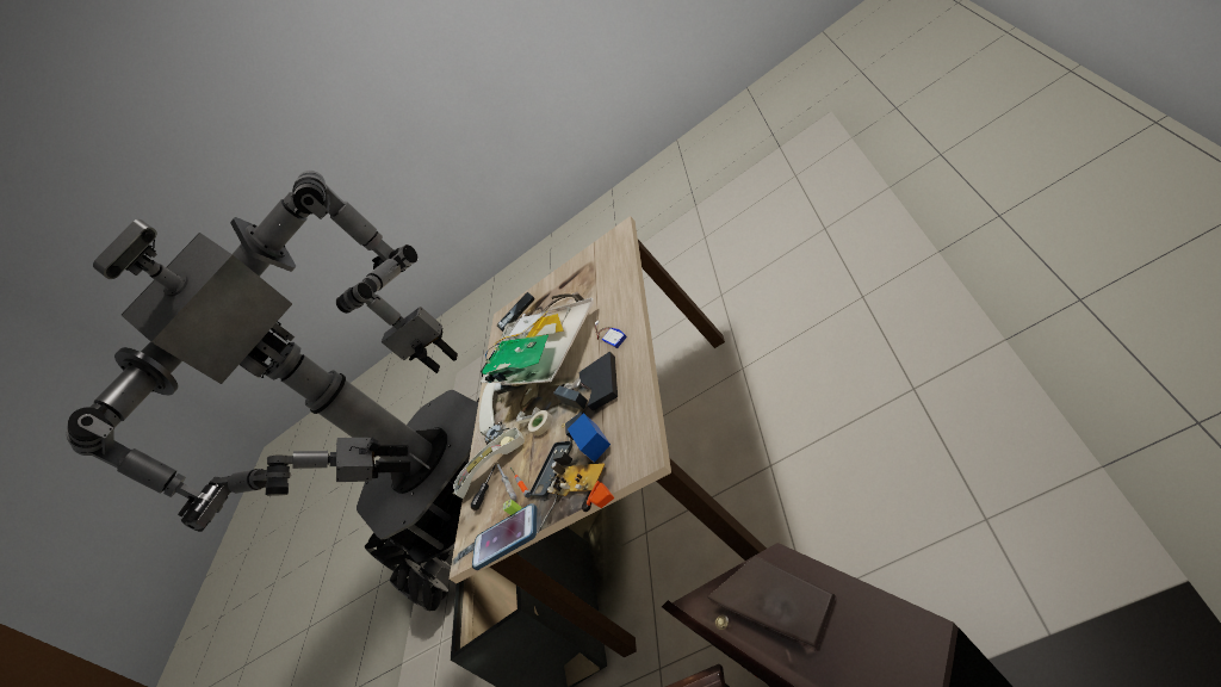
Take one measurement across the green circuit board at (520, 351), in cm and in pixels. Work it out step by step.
Real size ~ 18.6 cm
Opposite edges: (481, 373), (548, 337)
Apparent size = sqrt((548 - 481)**2 + (373 - 337)**2) = 76 px
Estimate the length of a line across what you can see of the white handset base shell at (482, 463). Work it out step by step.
Real size ~ 21.3 cm
Opposite edges: (454, 490), (519, 430)
Apparent size = sqrt((519 - 454)**2 + (490 - 430)**2) = 88 px
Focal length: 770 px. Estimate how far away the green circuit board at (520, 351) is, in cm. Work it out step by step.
Distance from the camera = focal length * real size / apparent size = 770 * 18.6 / 76 = 188.4 cm
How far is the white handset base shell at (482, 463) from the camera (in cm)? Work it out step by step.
Distance from the camera = focal length * real size / apparent size = 770 * 21.3 / 88 = 186.4 cm
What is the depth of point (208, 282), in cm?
194.0
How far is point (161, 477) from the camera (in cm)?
192.4
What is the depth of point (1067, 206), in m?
1.894
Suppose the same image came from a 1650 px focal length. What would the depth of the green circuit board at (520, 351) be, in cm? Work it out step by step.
Distance from the camera = focal length * real size / apparent size = 1650 * 18.6 / 76 = 403.8 cm
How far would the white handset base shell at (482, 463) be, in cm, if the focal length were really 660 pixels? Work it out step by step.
Distance from the camera = focal length * real size / apparent size = 660 * 21.3 / 88 = 159.8 cm
